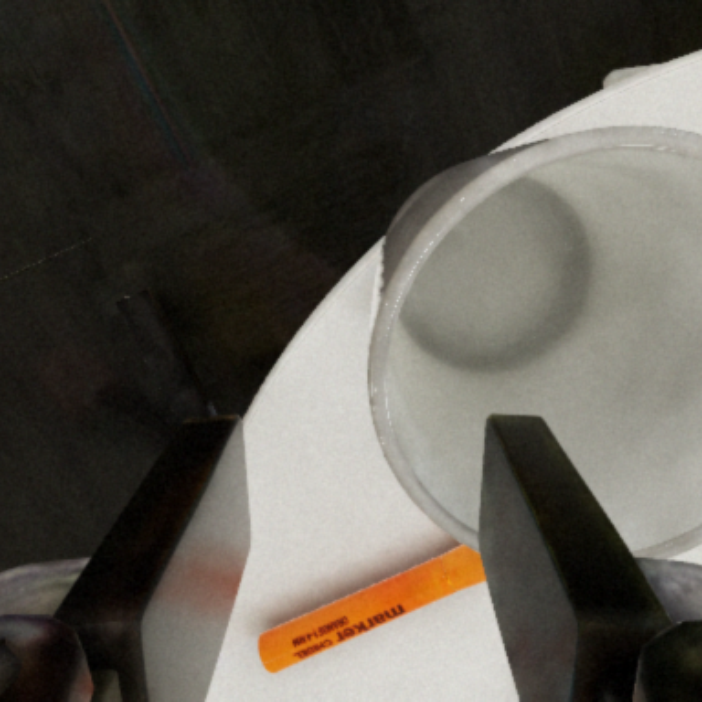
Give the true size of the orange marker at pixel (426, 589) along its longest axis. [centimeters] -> About 9.4 centimeters.
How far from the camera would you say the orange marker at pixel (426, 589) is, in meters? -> About 0.253 meters.
